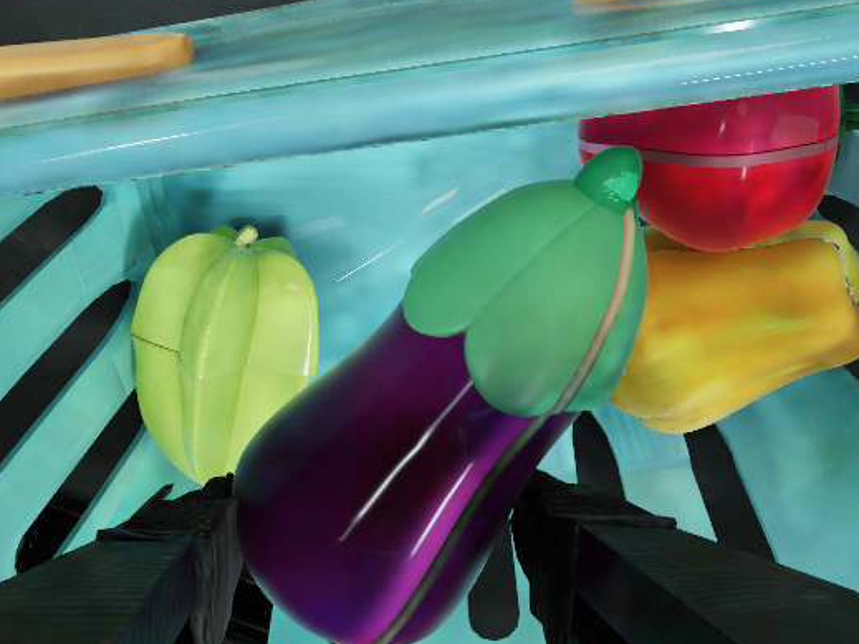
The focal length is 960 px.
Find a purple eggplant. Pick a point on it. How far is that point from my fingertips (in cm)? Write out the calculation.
Where the fingertips would meet: pixel (378, 492), depth ≈ 14.7 cm
Purple eggplant: pixel (464, 368), depth ≈ 11.8 cm
Ahead = object depth − fingertip depth = 11.8 − 14.7 = -2.9 cm
Right of the fingertips ≈ 1.0 cm
Down from the fingertips ≈ -2.0 cm
Total distance = √(ahead² + right² + down²) = √((-2.9)² + 1.0² + (-2.0)²) = 3.7 cm
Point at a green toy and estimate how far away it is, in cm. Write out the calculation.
Location: (240, 322)
Opposite edges: (135, 305), (317, 299)
Apparent span = √((317 − 135)² + (305 − 299)²) = 182 px
Real span ≈ 4.7 cm
Depth = focal length × real span / apparent span = 960 × 4.7 / 182 = 24.8 cm
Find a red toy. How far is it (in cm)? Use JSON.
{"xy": [700, 207], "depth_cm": 19.5}
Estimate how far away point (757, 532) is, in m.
0.318
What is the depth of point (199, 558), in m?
0.119
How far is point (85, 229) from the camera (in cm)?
24.4
